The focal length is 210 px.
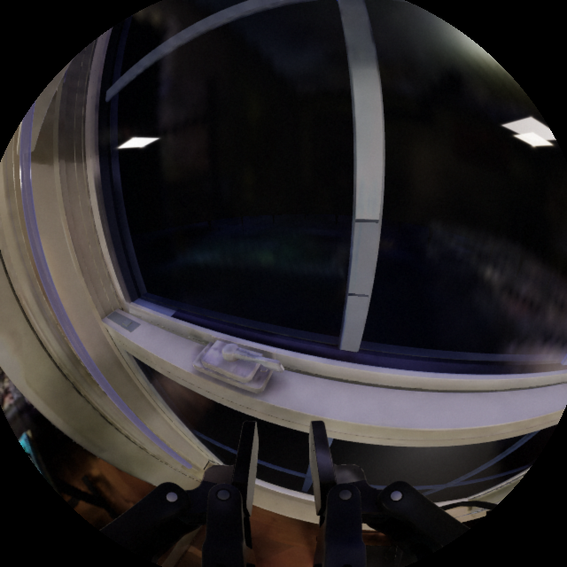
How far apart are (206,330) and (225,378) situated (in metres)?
0.053

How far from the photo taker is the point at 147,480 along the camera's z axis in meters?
0.381

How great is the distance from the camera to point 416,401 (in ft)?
0.361

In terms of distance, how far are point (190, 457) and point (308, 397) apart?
1.860 feet

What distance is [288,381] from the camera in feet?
0.459

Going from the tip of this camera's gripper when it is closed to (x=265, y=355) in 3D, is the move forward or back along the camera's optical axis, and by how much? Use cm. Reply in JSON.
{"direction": "forward", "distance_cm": 6.4}

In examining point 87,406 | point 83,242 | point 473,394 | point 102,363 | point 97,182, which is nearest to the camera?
point 473,394

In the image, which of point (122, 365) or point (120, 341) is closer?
point (120, 341)

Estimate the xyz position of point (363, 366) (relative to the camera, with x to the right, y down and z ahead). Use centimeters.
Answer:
(5.6, 5.8, 13.4)

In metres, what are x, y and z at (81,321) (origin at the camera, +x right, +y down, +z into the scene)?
(-0.271, 0.050, 0.190)

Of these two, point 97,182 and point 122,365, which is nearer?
point 97,182

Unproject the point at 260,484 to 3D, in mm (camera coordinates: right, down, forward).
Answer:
(-62, 554, 399)

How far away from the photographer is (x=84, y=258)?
0.573 feet

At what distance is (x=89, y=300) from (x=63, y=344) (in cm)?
15.8

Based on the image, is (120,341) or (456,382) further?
(120,341)

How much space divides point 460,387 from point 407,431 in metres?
0.060

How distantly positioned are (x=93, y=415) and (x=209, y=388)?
0.461m

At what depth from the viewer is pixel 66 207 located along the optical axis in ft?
0.445

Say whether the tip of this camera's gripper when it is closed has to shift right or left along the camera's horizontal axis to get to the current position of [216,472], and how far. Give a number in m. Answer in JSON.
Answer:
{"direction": "left", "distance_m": 0.027}

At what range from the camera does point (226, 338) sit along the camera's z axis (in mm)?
166

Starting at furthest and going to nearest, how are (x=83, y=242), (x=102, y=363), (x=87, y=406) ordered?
1. (x=87, y=406)
2. (x=102, y=363)
3. (x=83, y=242)

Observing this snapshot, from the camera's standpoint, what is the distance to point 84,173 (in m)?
0.144

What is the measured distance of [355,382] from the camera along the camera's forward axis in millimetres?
139

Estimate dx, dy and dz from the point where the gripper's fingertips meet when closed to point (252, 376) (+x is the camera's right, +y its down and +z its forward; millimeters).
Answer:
(-22, -13, 43)

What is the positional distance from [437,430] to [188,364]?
0.190 m

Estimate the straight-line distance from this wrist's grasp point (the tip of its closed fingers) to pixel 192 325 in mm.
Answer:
128

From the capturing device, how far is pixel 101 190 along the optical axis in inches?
6.01
